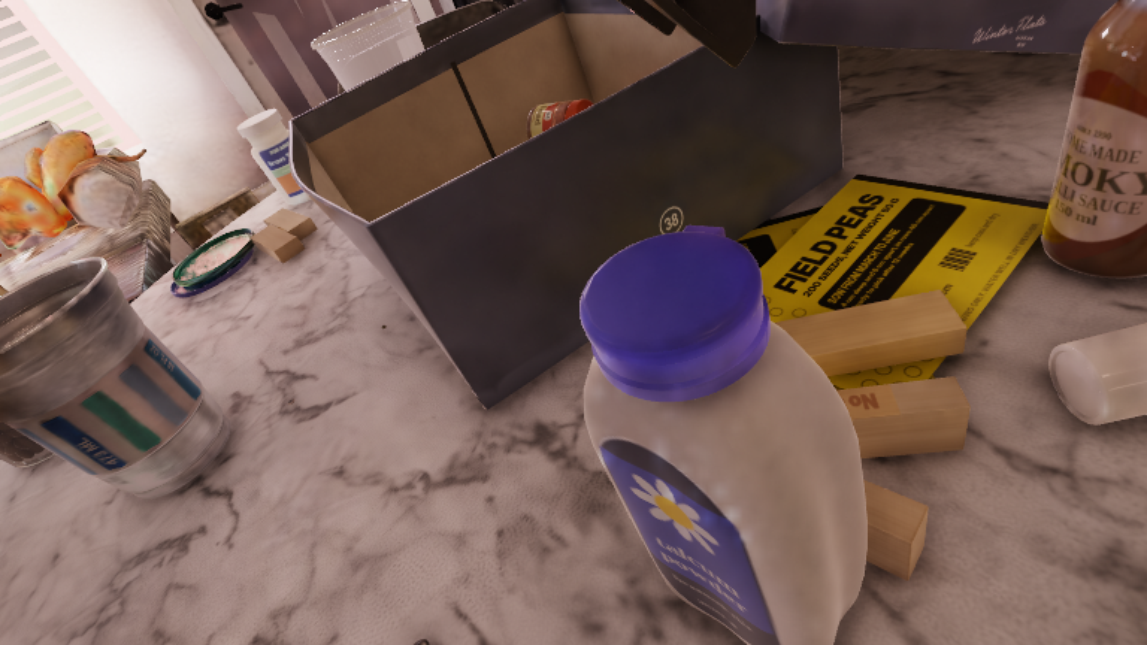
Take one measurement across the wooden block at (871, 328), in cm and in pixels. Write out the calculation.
Actual size ≈ 2.8 cm
Endpoints: (866, 304), (879, 367)
Size in the image = sqrt((879 - 866)^2 + (367 - 304)^2) = 64 px
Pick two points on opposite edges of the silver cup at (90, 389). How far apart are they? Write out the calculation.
Actual size ≈ 14.6 cm
Endpoints: (12, 289), (171, 492)
Size in the image = sqrt((171 - 12)^2 + (492 - 289)^2) = 258 px
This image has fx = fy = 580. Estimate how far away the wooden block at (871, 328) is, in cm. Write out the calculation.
Depth = focal length * actual size / size in the image = 580 * 2.8 / 64 = 25.4 cm
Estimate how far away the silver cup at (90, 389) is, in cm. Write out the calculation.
Depth = focal length * actual size / size in the image = 580 * 14.6 / 258 = 32.8 cm
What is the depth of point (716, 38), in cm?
20.5
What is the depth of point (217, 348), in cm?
46.9
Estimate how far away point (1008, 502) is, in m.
0.20
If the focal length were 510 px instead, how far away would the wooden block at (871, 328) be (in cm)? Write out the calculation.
Depth = focal length * actual size / size in the image = 510 * 2.8 / 64 = 22.3 cm
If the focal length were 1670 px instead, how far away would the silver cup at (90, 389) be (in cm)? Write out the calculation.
Depth = focal length * actual size / size in the image = 1670 * 14.6 / 258 = 94.5 cm
